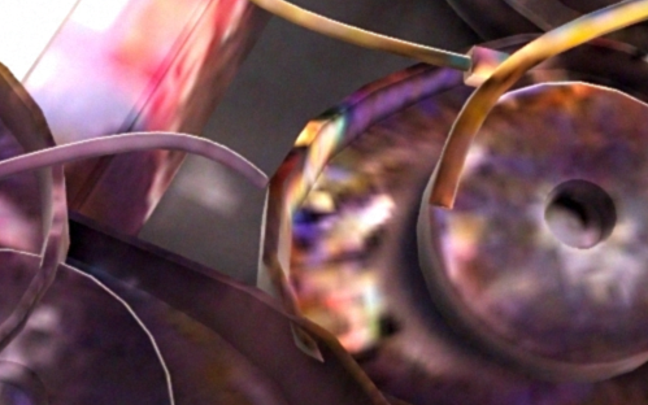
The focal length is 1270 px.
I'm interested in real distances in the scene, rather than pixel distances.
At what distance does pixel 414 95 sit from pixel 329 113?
1.9 cm

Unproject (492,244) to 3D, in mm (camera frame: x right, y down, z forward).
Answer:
(25, 6, 185)

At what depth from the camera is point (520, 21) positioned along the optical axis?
0.715 ft

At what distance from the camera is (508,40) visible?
0.20 metres

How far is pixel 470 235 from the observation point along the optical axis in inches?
7.30

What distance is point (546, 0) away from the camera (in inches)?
8.87

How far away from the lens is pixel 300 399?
0.18 metres

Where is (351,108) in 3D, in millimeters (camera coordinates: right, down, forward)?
(4, -14, 195)

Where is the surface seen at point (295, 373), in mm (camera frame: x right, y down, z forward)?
(-4, 25, 184)

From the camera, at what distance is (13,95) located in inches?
7.09

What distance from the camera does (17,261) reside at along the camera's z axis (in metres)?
0.17

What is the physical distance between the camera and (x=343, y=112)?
19.4 centimetres

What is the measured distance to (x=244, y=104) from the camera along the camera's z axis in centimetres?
24.9
